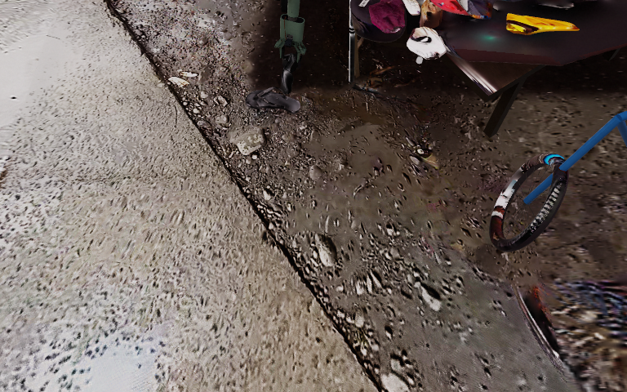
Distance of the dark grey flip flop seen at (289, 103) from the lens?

Looks like 2.48 metres.

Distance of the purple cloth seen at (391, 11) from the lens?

Looks like 2.03 metres.

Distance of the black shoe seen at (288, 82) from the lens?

Looks like 2.46 metres.

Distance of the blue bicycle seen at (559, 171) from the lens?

Looks like 1.83 metres.

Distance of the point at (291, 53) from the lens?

Looks like 2.57 metres.

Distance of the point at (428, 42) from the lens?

Looks like 1.99 metres.

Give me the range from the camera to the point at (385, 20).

Estimated at 2.00 metres.

